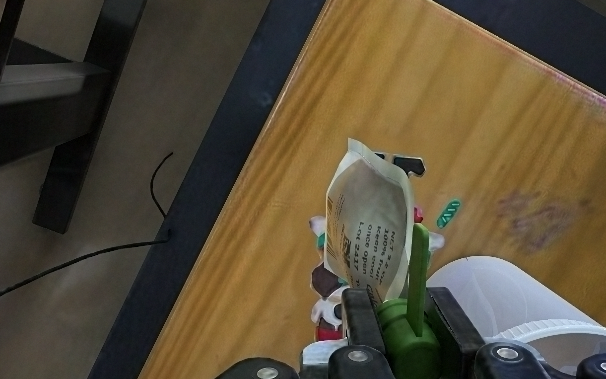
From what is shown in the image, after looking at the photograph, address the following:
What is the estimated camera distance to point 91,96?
3.620ft

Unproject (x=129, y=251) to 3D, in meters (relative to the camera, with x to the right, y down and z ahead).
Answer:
(-0.401, 0.144, 1.376)

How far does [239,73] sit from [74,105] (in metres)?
0.33

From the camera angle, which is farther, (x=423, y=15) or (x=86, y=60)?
(x=86, y=60)

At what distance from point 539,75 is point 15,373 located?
146.0cm

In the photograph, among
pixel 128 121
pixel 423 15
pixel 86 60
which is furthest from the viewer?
pixel 128 121

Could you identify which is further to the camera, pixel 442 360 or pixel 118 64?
pixel 118 64

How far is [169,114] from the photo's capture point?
1.30 meters

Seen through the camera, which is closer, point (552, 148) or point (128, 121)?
point (552, 148)

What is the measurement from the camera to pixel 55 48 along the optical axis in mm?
1269

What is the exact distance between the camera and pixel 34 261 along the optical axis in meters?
1.38

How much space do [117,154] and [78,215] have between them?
0.17 meters

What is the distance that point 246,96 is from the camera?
90.2 cm

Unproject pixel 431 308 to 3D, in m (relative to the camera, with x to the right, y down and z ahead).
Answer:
(0.033, 0.031, 0.154)

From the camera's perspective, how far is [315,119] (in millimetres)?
377

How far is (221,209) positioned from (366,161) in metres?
0.73

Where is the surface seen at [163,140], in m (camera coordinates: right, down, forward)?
(-0.310, -0.109, 1.317)

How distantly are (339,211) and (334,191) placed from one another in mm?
22

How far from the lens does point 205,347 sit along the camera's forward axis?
0.41 metres

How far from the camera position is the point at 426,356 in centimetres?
14.2

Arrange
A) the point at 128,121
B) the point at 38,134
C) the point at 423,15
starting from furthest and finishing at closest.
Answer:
the point at 128,121 → the point at 38,134 → the point at 423,15

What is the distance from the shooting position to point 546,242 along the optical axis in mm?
397

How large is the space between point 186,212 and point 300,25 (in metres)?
0.34
